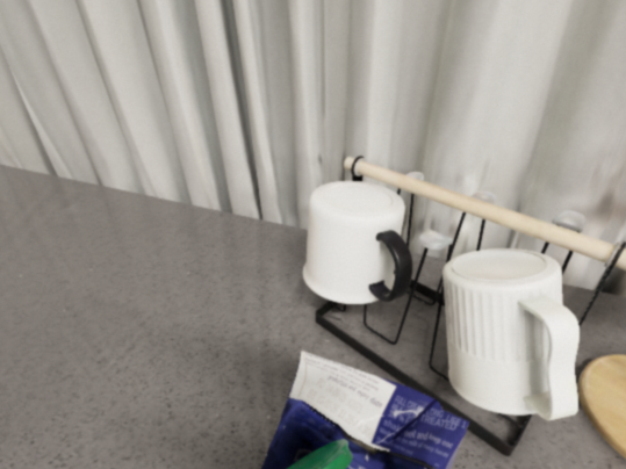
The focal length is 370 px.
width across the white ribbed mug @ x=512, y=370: 8.8 centimeters.
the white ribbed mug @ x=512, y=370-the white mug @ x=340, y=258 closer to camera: The white ribbed mug.
